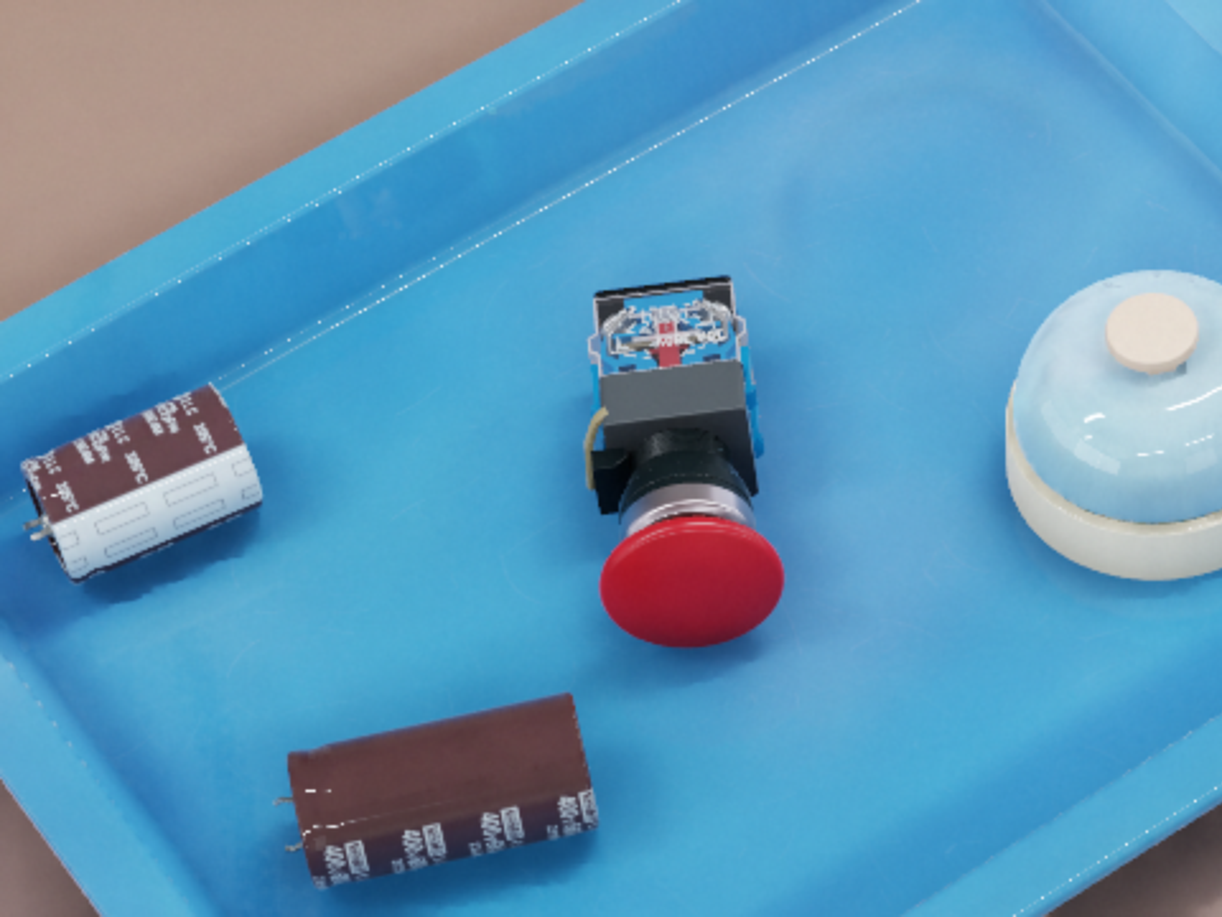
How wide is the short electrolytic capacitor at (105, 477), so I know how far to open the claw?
0.029 m
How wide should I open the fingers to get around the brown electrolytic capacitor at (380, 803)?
0.030 m
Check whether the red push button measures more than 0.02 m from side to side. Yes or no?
yes
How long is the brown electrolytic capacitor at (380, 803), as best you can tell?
0.061 m
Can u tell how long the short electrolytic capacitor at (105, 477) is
0.048 m
